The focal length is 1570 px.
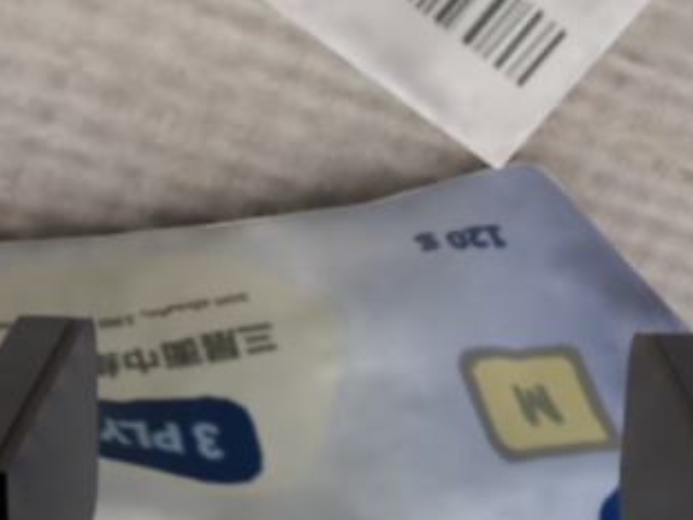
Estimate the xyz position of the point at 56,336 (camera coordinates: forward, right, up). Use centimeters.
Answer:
(14.6, -2.7, -0.7)

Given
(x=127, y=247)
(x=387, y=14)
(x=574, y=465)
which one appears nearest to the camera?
(x=387, y=14)

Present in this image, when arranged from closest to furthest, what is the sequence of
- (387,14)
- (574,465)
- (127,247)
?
(387,14) < (574,465) < (127,247)

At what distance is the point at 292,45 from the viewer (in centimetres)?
32.9

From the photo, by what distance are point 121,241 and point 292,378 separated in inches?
2.36

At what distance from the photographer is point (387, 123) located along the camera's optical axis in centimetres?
34.7

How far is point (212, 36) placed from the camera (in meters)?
0.321

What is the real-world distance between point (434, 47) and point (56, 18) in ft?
0.368

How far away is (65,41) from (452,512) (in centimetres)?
12.1

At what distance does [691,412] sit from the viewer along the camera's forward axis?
133mm

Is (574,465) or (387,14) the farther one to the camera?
(574,465)

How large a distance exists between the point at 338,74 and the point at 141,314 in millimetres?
69

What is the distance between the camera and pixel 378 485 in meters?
0.277

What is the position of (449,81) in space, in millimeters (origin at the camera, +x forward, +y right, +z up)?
(225, 15, 26)

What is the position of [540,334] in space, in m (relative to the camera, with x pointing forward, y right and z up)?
(0.311, 0.039, -0.015)

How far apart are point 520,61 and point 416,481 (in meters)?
0.085

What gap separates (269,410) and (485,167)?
0.334 ft

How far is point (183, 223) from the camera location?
34.3 centimetres

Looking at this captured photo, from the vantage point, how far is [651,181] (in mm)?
383

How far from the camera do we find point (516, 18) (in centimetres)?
22.4

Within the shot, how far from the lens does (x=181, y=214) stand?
341 millimetres
